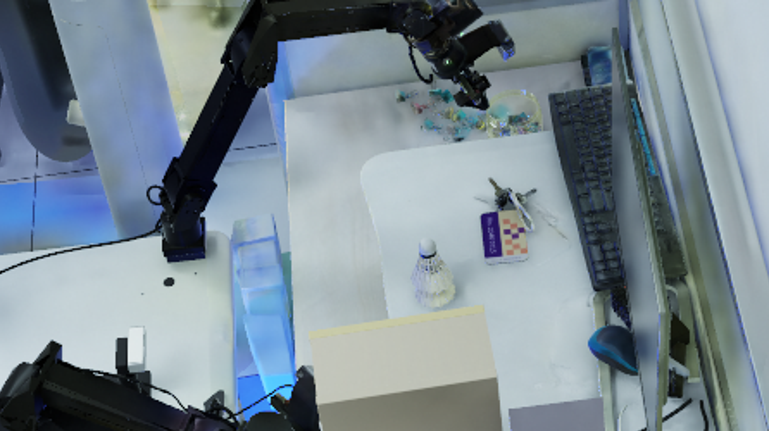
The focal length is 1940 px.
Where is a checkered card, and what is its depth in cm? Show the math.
Location: (504, 231)
Edges: (483, 239), (525, 234)
Size in the image = sqrt((525 - 483)^2 + (239 - 234)^2) = 42 px
Physical size ≈ 6.5 cm
Depth = focal length * physical size / size in the image = 1940 * 6.5 / 42 = 300.2 cm
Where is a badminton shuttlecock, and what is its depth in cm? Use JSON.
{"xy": [425, 281], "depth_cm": 286.6}
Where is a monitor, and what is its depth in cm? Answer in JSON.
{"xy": [650, 283], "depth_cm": 238.8}
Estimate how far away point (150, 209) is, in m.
3.363
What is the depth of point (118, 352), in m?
2.815
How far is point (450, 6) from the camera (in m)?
2.941
